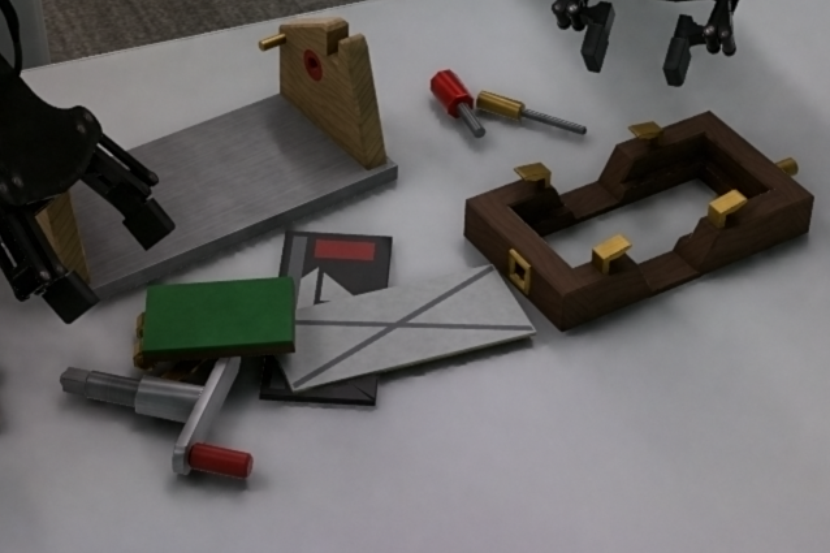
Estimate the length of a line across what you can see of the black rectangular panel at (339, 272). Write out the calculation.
True span ≈ 5.5 cm
Edge pixels: (279, 269), (388, 275)
Apparent span = sqrt((388 - 279)^2 + (275 - 269)^2) = 109 px
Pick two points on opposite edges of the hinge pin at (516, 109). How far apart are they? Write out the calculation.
True span ≈ 6.5 cm
Edge pixels: (477, 98), (586, 131)
Apparent span = sqrt((586 - 477)^2 + (131 - 98)^2) = 114 px
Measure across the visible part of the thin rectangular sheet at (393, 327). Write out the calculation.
True span ≈ 12.6 cm
Edge pixels: (274, 356), (514, 298)
Apparent span = sqrt((514 - 274)^2 + (356 - 298)^2) = 247 px
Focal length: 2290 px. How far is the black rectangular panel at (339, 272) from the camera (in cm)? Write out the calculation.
Depth = focal length * true span / apparent span = 2290 * 5.5 / 109 = 115.6 cm
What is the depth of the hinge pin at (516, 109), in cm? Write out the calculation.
Depth = focal length * true span / apparent span = 2290 * 6.5 / 114 = 130.6 cm
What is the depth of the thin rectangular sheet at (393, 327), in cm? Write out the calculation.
Depth = focal length * true span / apparent span = 2290 * 12.6 / 247 = 116.8 cm
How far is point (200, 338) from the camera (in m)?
1.080
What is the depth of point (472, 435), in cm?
107.4
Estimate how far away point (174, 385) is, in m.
1.065
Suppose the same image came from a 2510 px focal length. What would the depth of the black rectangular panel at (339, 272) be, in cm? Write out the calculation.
Depth = focal length * true span / apparent span = 2510 * 5.5 / 109 = 126.7 cm
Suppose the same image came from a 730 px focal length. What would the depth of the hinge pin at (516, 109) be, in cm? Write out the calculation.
Depth = focal length * true span / apparent span = 730 * 6.5 / 114 = 41.6 cm
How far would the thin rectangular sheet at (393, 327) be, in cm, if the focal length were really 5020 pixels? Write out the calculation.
Depth = focal length * true span / apparent span = 5020 * 12.6 / 247 = 256.1 cm
